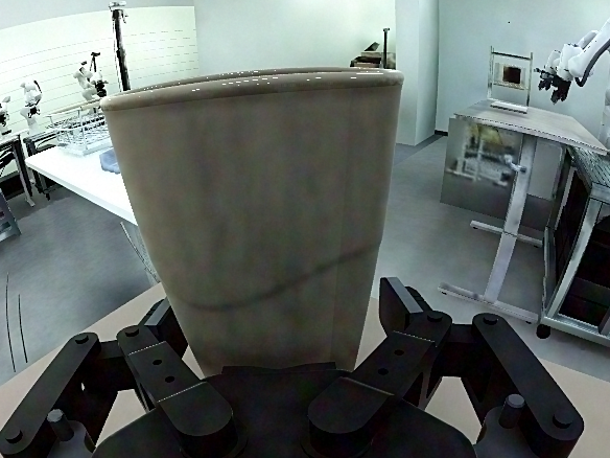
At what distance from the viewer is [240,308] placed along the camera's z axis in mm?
83

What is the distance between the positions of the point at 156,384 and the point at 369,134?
0.07 m

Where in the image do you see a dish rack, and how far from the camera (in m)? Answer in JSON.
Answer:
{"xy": [90, 145], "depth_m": 0.926}

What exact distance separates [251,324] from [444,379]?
14.5 cm

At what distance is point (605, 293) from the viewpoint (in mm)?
1061

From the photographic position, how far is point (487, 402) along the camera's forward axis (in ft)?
0.26

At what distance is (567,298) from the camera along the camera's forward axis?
1193 millimetres

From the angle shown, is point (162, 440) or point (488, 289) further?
point (488, 289)

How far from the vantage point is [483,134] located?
1.73 metres

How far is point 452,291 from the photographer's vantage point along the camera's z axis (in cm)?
158.9

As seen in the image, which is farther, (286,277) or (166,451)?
(286,277)

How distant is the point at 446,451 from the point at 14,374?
191.1cm

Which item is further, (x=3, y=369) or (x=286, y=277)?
(x=3, y=369)

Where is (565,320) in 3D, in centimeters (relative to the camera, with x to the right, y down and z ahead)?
(118.0, 39.5, 117.3)

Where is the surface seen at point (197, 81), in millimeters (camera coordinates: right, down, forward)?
(-42, -59, 121)

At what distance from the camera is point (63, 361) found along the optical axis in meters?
0.08

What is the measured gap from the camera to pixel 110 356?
3.68 inches

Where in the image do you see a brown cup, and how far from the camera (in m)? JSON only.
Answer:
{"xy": [283, 173], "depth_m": 0.065}

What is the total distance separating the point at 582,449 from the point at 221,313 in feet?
0.66
